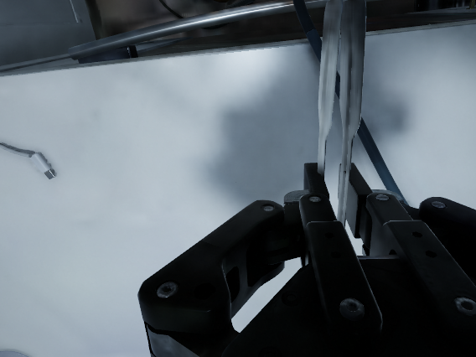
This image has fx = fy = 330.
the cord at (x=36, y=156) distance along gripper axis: 87 millimeters.
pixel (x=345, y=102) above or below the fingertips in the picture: Above.
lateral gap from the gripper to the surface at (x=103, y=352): Left: 213 millimeters.
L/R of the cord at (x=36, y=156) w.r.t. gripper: Left.
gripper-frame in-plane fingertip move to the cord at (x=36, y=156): Move 217 millimeters to the left and 21 millimeters down.
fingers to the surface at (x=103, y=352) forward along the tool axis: 100 millimeters.
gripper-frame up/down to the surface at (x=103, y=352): Down: 257 millimeters.
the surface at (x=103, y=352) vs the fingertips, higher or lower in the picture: Lower.
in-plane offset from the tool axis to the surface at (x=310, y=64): Left: 1 millimeter and up: 50 millimeters.
